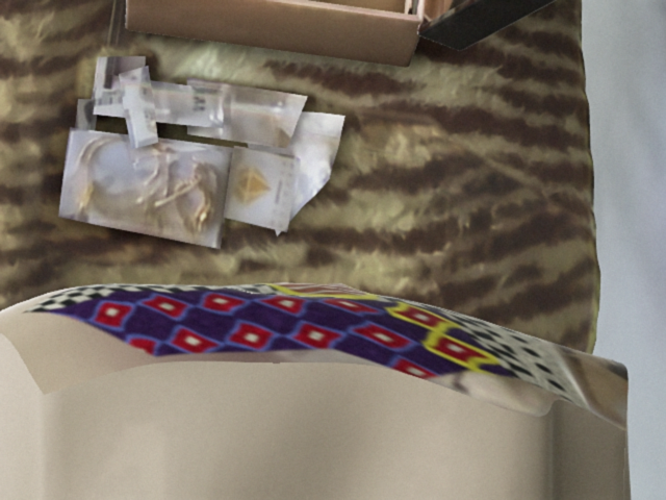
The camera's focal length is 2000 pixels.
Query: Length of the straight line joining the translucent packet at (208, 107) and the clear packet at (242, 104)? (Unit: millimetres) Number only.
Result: 18
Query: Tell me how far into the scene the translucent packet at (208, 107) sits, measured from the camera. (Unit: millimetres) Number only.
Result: 1015
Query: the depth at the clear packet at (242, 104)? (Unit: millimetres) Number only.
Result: 1020
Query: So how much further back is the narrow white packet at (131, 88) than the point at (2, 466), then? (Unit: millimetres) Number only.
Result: 288
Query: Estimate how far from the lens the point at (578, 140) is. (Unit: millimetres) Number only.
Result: 1038
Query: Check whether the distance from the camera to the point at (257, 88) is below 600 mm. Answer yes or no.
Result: No.
